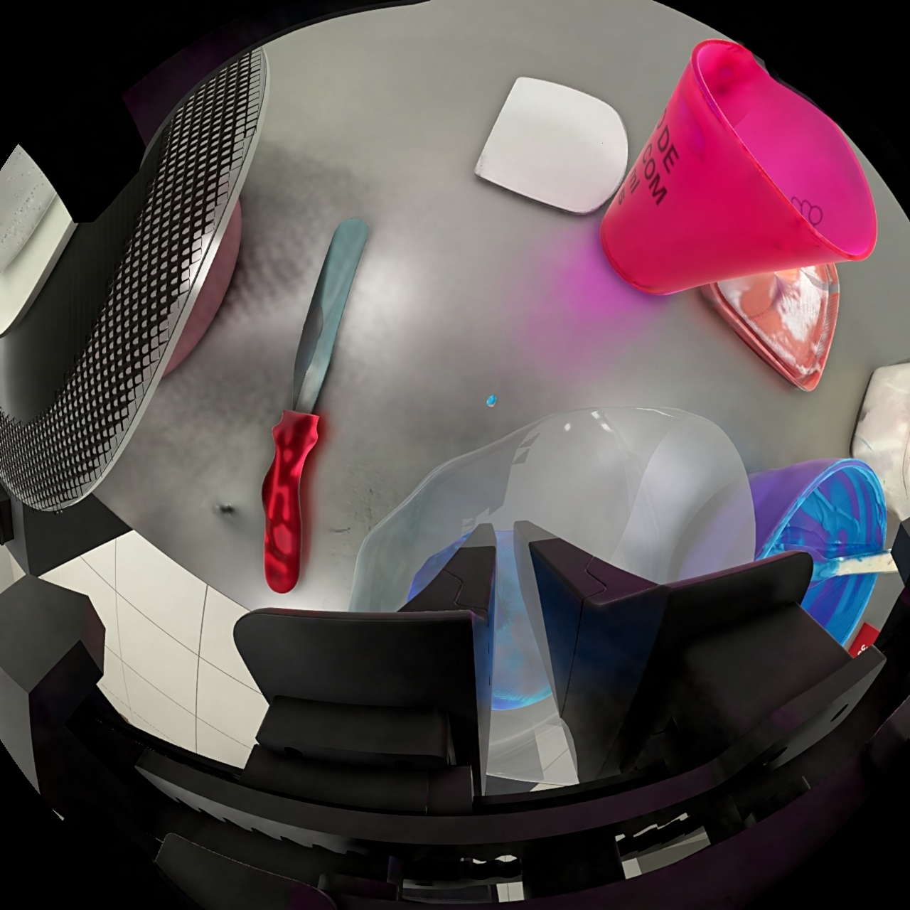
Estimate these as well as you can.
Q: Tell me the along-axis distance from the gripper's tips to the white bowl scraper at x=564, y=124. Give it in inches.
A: Around 4.3 inches.
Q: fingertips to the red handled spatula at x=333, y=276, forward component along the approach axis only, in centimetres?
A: Around 9.7 centimetres.
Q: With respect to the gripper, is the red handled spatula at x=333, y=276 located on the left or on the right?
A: Left.
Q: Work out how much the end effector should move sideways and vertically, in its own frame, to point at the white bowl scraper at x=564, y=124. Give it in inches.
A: Right by 2.1 inches, up by 8.1 inches.
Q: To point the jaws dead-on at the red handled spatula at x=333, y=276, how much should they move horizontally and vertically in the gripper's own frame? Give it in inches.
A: Left by 3.1 inches, up by 3.8 inches.
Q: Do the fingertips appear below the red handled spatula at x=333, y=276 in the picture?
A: Yes.
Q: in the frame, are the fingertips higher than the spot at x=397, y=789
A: Yes.
